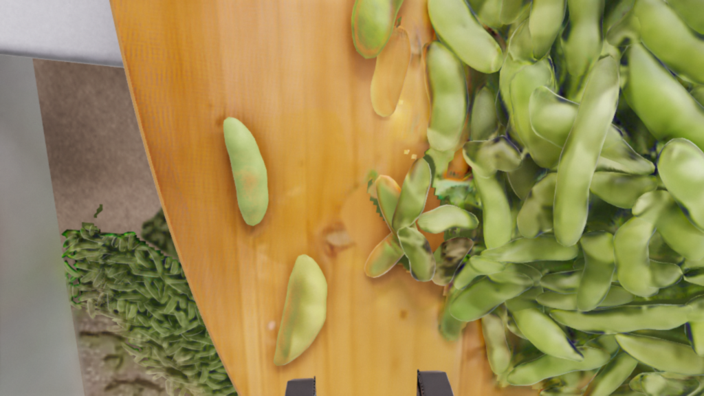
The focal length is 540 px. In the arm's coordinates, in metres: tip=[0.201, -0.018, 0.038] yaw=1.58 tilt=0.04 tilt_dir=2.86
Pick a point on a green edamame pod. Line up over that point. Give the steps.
Green edamame pod: pixel (298, 316)
Going straight down, the gripper lands at: (355, 290)
Offset right in the image ~ -0.025 m
Offset up in the image ~ -0.007 m
Image right, in the arm's axes = (cos(yaw), sin(yaw)) = (cos(1.58), sin(1.58)) = (-0.009, 1.000)
Image up, in the arm's axes = (-sin(yaw), cos(yaw)) = (-1.000, -0.009)
Move = offset right * image right + offset up * image up = -0.025 * (-0.009, 1.000) + (-0.007) * (-1.000, -0.009) = (0.007, -0.025) m
New position = tip + move = (0.201, -0.018) + (0.007, -0.025) = (0.208, -0.043) m
Length of the move = sqrt(0.007**2 + (-0.025)**2) = 0.026 m
Lined up to begin with (within 0.02 m)? 0.026 >= 0.02, so no
